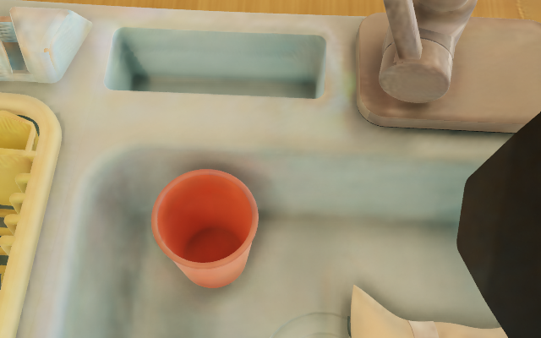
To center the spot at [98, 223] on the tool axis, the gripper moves 64 millimetres left and 81 millimetres down.
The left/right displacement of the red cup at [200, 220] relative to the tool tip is 24 millimetres left.
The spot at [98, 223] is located 175 millimetres from the end effector's fingertips.
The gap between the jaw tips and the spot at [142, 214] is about 206 millimetres.
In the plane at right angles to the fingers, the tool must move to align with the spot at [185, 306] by 31 millimetres left and 127 millimetres down.
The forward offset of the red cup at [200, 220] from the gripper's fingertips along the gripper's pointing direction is 166 millimetres.
